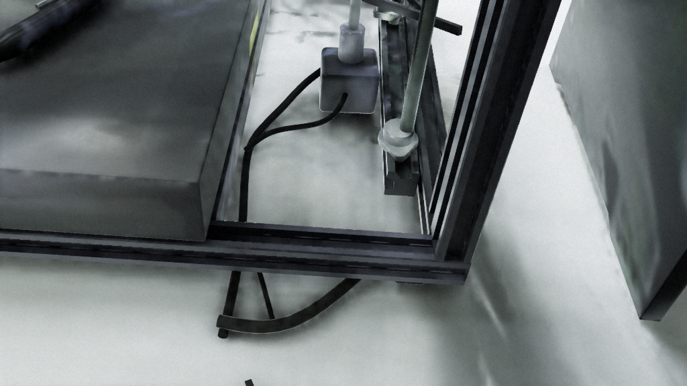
How far away from the viewer does pixel (157, 54) sit?
0.375 m
Now find how far pixel (235, 145) is from pixel (277, 202).
0.046 m
What's the camera's distance to pixel (367, 129)?
0.464 m
Which object has the greater depth, pixel (235, 145) or pixel (498, 97)?
pixel (235, 145)
camera to pixel (439, 212) distance pls
0.323 m
What depth does the camera see pixel (555, 203) at?
0.420 m
Is pixel (277, 202) less than 0.2 m from the camera?
no
Estimate the distance that separates pixel (367, 129) and pixel (439, 212).
0.156 m
